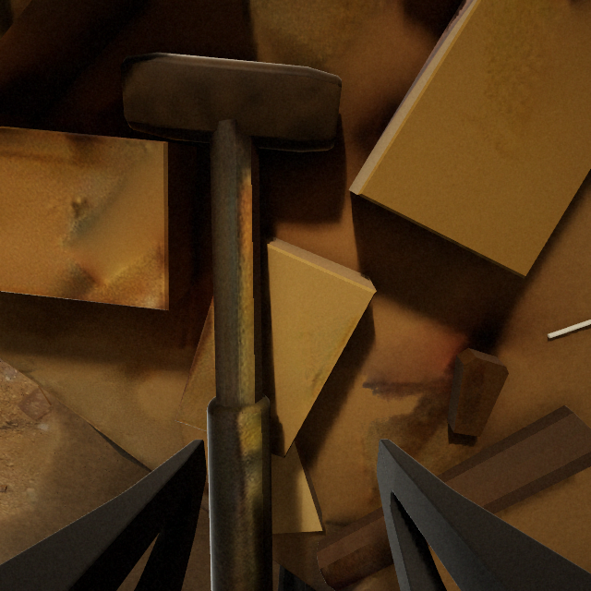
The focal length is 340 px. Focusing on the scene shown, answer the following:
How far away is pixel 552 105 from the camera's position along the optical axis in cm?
13.7

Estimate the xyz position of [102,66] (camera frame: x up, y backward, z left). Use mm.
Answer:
(117, -171, 98)

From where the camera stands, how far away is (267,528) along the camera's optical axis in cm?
16.8

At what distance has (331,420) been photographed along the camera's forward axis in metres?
0.246

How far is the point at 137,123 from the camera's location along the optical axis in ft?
0.511

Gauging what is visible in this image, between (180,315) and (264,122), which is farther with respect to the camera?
(180,315)

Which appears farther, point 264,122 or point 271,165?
point 271,165

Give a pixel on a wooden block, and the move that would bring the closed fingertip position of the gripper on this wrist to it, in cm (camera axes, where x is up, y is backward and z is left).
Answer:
(78, 199), offset (9.5, -4.6, 9.8)

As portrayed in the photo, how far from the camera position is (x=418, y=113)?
0.140 meters

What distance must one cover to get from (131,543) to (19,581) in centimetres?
1.8

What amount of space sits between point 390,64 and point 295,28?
0.049 m

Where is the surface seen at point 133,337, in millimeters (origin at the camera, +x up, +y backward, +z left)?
(-28, -227, 109)

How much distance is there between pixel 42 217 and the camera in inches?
6.18

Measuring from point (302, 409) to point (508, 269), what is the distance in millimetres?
131

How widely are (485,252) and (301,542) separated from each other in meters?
0.285

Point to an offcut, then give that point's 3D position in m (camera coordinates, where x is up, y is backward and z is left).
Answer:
(476,408), at (-0.075, -0.223, -0.120)

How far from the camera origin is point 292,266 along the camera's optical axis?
180 millimetres

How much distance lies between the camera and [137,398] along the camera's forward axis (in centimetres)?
24.5

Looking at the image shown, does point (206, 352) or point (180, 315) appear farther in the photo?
point (180, 315)

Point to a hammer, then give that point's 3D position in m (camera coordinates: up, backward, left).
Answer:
(177,100), at (0.087, -0.150, 0.052)
